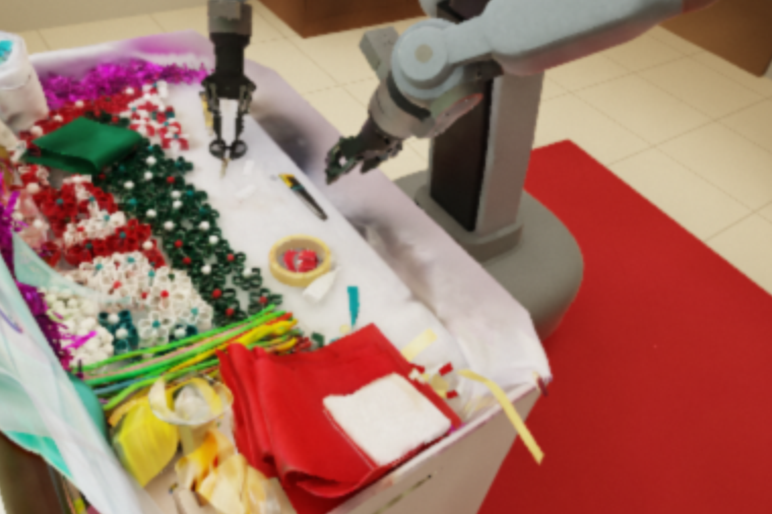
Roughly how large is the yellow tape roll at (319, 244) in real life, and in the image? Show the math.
Actual span ≈ 9.1 cm
Opposite edges: (268, 260), (330, 260)
Span in pixels = 330 - 268 = 62 px
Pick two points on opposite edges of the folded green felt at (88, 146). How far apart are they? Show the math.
Actual span ≈ 14.1 cm
Opposite edges: (39, 136), (125, 155)
Span in pixels = √((125 - 39)² + (155 - 136)²) = 88 px
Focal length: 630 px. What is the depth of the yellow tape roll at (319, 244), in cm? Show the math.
Distance from the camera = focal length × actual span / span in pixels = 630 × 9.1 / 62 = 92.5 cm
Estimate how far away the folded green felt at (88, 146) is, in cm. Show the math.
Distance from the camera = focal length × actual span / span in pixels = 630 × 14.1 / 88 = 100.9 cm
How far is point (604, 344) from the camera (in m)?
1.69
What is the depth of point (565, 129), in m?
2.51
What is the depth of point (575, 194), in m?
2.18
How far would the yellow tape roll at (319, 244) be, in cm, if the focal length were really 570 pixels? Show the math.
Distance from the camera = focal length × actual span / span in pixels = 570 × 9.1 / 62 = 83.7 cm
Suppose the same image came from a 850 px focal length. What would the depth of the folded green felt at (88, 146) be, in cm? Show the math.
Distance from the camera = focal length × actual span / span in pixels = 850 × 14.1 / 88 = 136.2 cm
